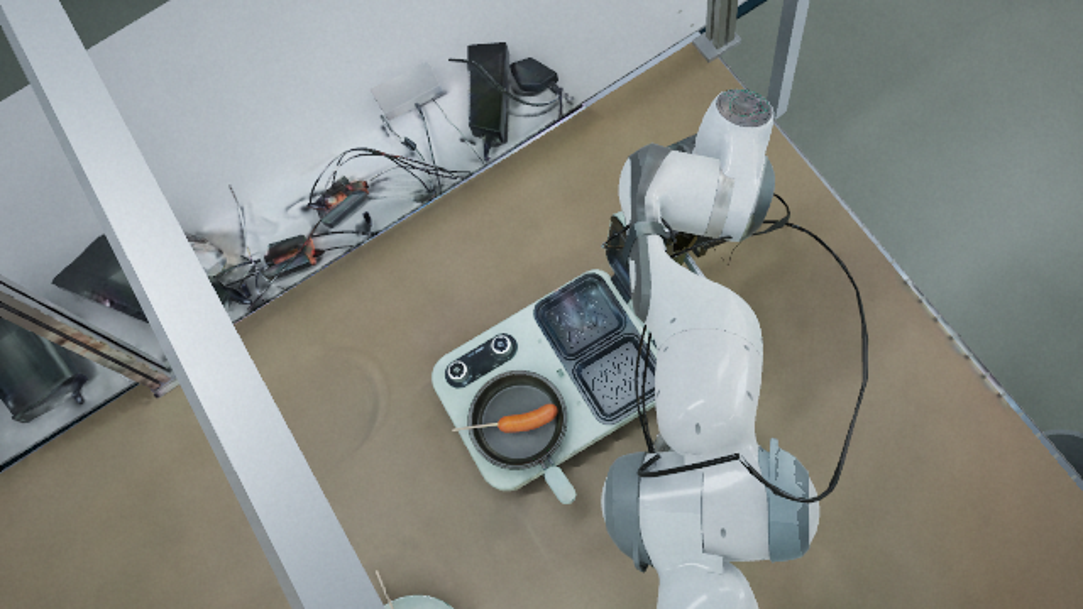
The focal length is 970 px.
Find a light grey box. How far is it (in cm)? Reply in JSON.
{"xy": [412, 92], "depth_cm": 187.6}
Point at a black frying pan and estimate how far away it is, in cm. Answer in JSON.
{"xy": [520, 396], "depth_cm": 161.5}
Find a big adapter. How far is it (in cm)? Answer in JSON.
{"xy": [479, 109], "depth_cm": 182.7}
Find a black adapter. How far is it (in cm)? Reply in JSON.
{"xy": [533, 70], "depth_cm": 185.7}
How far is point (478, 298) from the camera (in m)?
1.737
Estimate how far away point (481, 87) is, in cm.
184.3
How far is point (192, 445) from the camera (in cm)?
171.6
